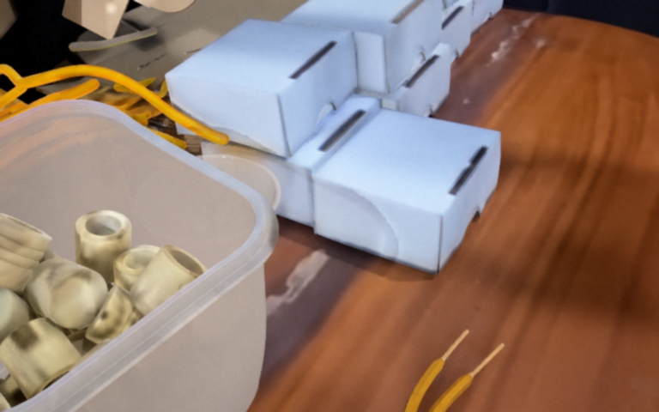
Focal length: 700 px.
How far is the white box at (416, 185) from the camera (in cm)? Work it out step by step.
Physical size ~ 7.7 cm
Edge pixels: (330, 157), (483, 208)
Apparent size = sqrt((483 - 330)**2 + (208 - 157)**2) = 161 px
Depth = focal length * physical size / apparent size = 700 * 7.7 / 161 = 33.5 cm
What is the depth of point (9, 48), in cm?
45.7
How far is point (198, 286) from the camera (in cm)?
18.8
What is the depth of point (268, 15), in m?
0.48
